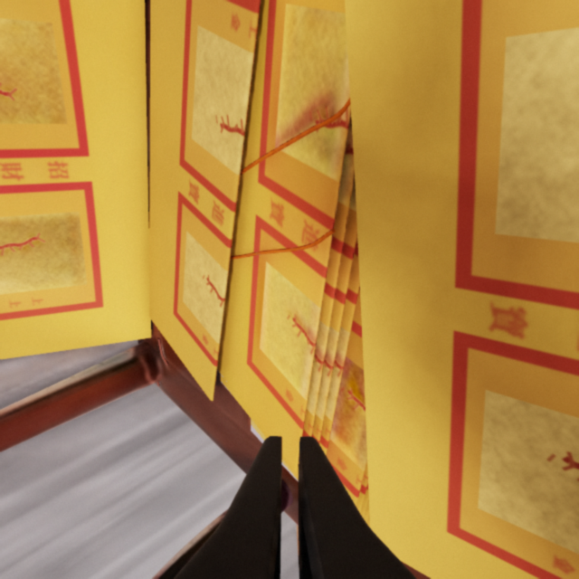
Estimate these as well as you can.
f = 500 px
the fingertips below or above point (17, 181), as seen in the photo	Below.
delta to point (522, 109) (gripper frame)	Right 79mm, up 59mm, forward 99mm.
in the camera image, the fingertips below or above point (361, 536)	Above.
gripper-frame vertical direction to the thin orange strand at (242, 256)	Down.
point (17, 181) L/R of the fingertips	Left.
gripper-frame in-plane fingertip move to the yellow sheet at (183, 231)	Left 78mm, down 48mm.
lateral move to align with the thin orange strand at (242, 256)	Left 29mm.
